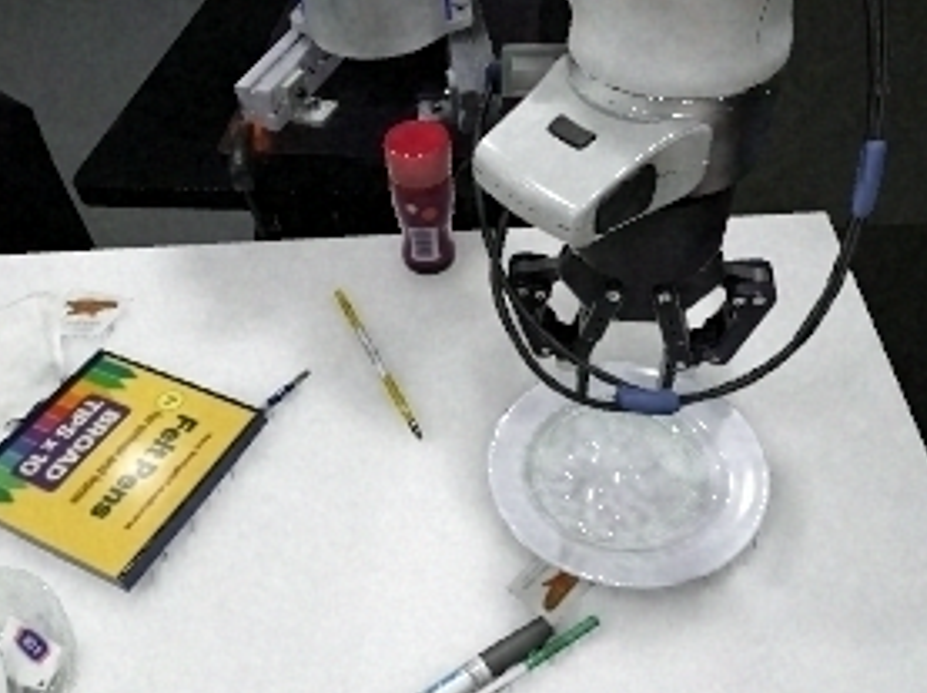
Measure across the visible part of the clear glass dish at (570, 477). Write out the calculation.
Actual size ≈ 11.9 cm
Edge pixels: (525, 463), (706, 488)
Size in the image = √((706 - 525)² + (488 - 463)²) = 183 px
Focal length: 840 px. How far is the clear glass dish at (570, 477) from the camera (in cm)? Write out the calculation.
Distance = focal length · actual size / size in the image = 840 · 11.9 / 183 = 54.6 cm
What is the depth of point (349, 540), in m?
0.566
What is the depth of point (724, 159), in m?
0.340
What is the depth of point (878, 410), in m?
0.597
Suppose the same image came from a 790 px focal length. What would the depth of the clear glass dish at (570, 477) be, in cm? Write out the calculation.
Distance = focal length · actual size / size in the image = 790 · 11.9 / 183 = 51.4 cm
